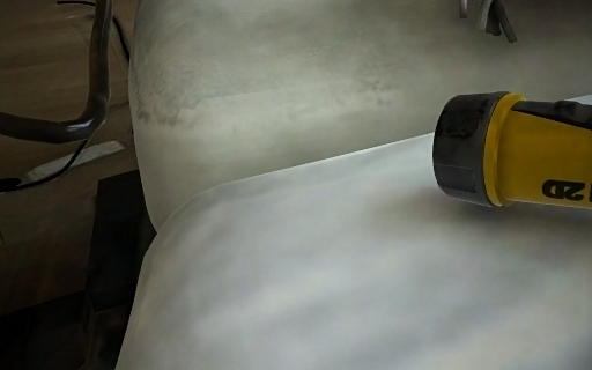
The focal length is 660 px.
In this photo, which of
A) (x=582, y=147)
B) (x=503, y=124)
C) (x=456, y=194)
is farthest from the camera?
(x=456, y=194)

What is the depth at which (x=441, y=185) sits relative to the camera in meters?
0.30

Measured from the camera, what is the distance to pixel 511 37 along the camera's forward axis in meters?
0.45

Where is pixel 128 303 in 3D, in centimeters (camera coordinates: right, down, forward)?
(-24.9, 17.7, 99.2)

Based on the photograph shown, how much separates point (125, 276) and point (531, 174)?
0.81 metres

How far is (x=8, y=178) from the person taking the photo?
4.407 ft

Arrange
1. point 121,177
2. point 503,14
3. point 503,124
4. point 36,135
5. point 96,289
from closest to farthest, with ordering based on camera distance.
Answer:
1. point 503,124
2. point 36,135
3. point 503,14
4. point 96,289
5. point 121,177

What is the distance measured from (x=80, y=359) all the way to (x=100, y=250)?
21.5 centimetres

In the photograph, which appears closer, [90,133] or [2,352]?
[90,133]

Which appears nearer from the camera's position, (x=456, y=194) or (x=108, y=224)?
(x=456, y=194)

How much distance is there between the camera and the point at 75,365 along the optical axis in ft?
2.89

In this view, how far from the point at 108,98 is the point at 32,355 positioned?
0.57 m

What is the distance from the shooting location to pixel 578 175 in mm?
260

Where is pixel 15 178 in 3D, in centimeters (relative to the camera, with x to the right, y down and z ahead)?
(-56.7, -1.3, 134.4)

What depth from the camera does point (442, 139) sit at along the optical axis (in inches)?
11.42

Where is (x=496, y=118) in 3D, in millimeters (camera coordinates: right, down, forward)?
(84, -28, 278)

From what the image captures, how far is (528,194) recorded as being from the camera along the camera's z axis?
27.9cm

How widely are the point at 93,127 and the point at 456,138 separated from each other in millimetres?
207

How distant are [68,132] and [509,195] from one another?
9.29 inches

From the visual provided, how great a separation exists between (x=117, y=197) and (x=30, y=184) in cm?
26.0

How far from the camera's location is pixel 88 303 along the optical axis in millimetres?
954

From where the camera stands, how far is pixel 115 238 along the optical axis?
108.0 centimetres

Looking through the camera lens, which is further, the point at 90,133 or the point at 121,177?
the point at 121,177
